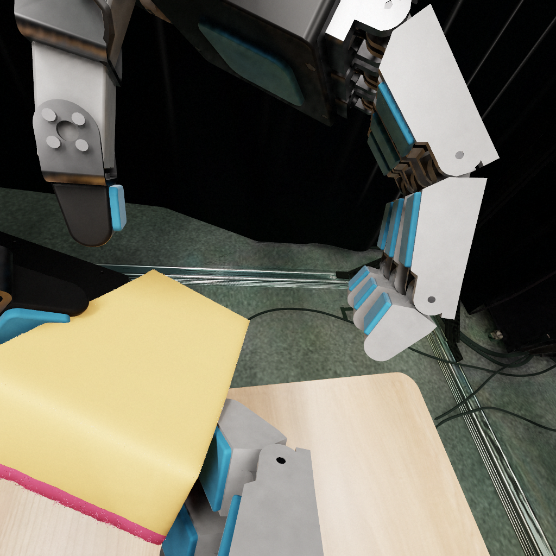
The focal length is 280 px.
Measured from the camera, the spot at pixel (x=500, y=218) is 115cm away.
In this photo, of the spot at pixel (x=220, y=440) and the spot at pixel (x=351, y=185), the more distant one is the spot at pixel (x=351, y=185).
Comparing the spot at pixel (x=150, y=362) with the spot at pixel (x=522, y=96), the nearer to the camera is the spot at pixel (x=150, y=362).
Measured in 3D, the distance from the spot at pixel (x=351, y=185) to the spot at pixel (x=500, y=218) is 63cm.
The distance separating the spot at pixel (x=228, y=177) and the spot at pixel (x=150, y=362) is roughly 114cm.
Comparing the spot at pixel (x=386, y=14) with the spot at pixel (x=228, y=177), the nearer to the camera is the spot at pixel (x=386, y=14).
